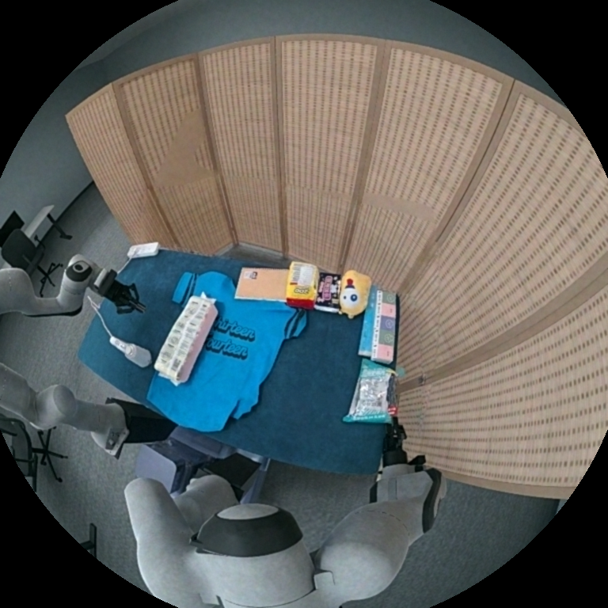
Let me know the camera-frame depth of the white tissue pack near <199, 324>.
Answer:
72.5 cm from the camera.
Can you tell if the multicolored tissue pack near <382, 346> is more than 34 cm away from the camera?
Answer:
Yep
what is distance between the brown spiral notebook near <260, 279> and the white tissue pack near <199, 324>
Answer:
approx 30.5 cm
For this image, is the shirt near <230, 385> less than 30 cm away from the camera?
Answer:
Nope
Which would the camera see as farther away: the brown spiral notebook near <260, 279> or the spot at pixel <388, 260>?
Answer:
Probably the spot at pixel <388, 260>.
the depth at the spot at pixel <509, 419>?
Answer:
About 41.2 cm from the camera.
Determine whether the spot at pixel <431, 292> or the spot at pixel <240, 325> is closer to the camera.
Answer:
It's the spot at pixel <240, 325>.
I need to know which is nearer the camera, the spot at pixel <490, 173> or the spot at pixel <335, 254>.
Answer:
That would be the spot at pixel <490, 173>.
